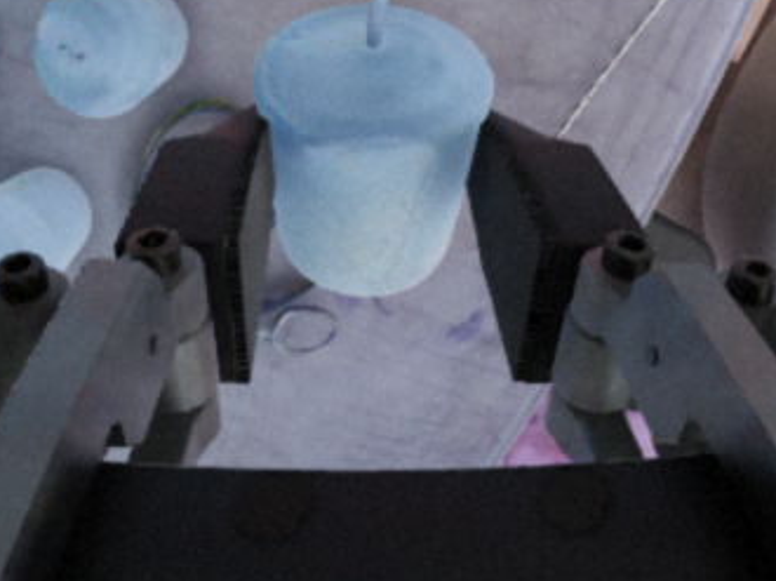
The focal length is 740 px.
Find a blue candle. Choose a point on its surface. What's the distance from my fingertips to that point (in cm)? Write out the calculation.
Where the fingertips would meet: at (369, 114), depth ≈ 13.2 cm
Blue candle: at (393, 121), depth ≈ 10.5 cm
Ahead = object depth − fingertip depth = 10.5 − 13.2 = -2.7 cm
Right of the fingertips ≈ 0.2 cm
Down from the fingertips ≈ 0.6 cm
Straight-line distance = √(ahead² + right² + down²) = √((-2.7)² + 0.2² + 0.6²) = 2.8 cm
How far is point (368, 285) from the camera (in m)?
0.131
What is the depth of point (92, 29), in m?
0.181
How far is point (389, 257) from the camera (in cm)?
12.4
